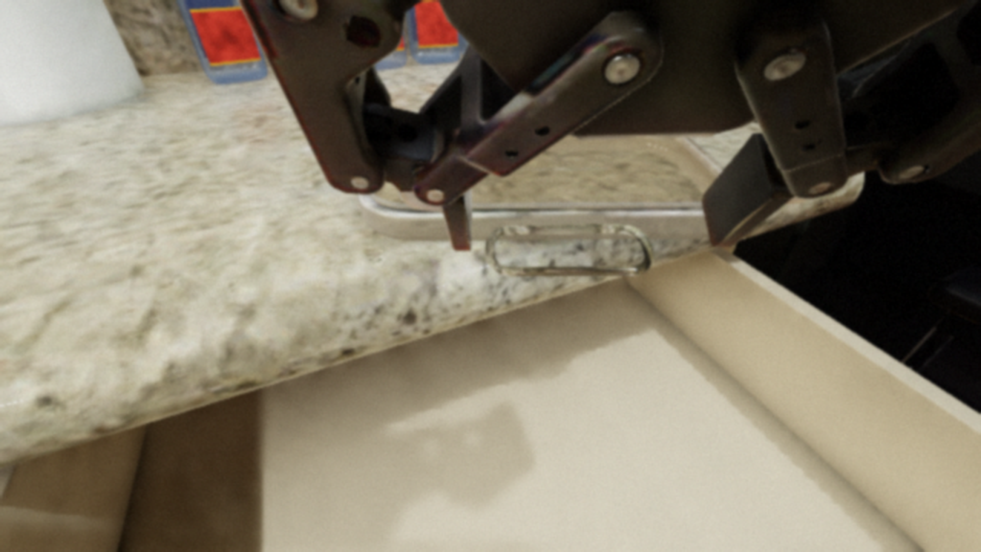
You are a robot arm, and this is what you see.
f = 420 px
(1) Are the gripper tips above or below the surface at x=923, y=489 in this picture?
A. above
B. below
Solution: A. above
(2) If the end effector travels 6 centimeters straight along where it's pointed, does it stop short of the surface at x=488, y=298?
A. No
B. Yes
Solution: A. No
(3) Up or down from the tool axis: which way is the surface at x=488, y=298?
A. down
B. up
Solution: A. down
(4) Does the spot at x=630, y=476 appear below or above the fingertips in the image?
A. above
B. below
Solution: B. below
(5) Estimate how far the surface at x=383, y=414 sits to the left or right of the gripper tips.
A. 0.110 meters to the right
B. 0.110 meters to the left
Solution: B. 0.110 meters to the left
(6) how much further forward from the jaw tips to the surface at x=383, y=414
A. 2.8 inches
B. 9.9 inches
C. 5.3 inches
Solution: C. 5.3 inches
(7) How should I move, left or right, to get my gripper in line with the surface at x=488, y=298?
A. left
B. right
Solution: A. left
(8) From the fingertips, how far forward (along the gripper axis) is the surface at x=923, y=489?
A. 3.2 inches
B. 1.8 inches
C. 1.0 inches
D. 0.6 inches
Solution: A. 3.2 inches
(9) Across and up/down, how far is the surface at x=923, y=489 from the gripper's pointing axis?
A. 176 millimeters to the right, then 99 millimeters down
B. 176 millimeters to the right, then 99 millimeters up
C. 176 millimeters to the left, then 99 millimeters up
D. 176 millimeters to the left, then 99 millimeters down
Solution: A. 176 millimeters to the right, then 99 millimeters down
